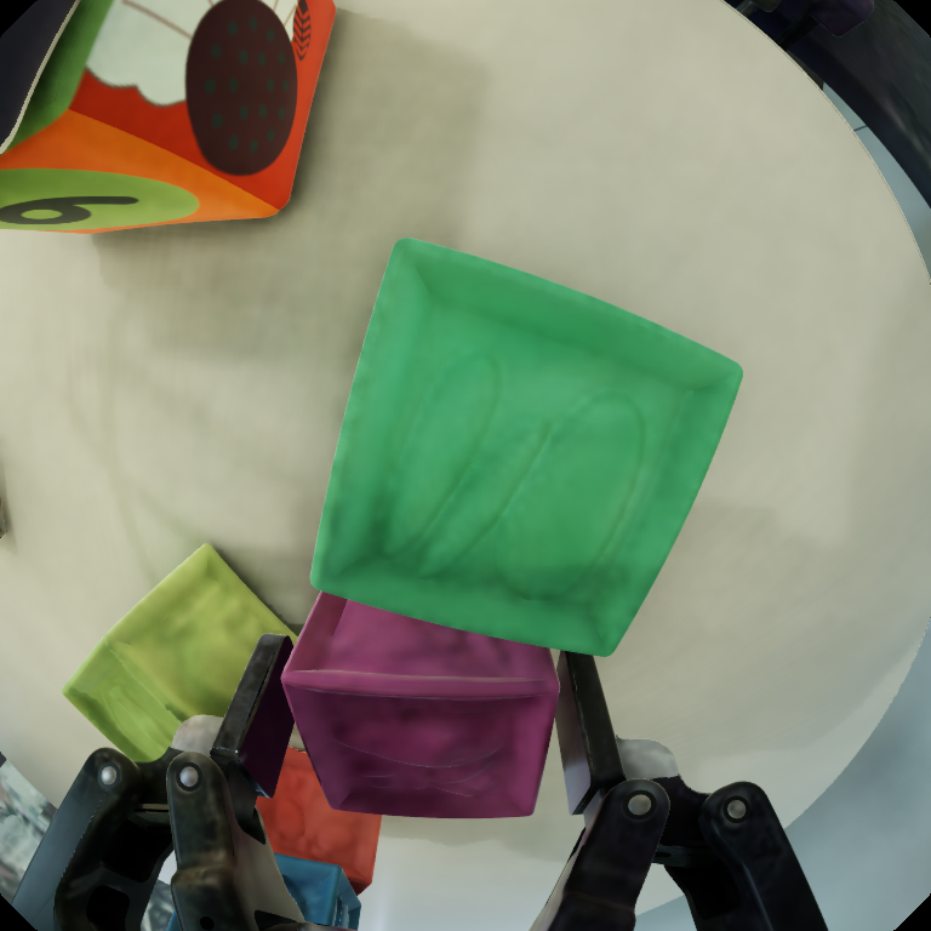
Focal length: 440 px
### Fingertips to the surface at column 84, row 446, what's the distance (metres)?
The surface at column 84, row 446 is 0.140 metres away.

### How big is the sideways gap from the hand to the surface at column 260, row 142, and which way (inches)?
That's 1.4 inches to the left.

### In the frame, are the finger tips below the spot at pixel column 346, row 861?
No.

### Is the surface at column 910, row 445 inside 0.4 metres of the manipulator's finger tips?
Yes.

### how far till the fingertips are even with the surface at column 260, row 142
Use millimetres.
The surface at column 260, row 142: 16 millimetres.

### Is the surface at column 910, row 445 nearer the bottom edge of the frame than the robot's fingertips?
No.

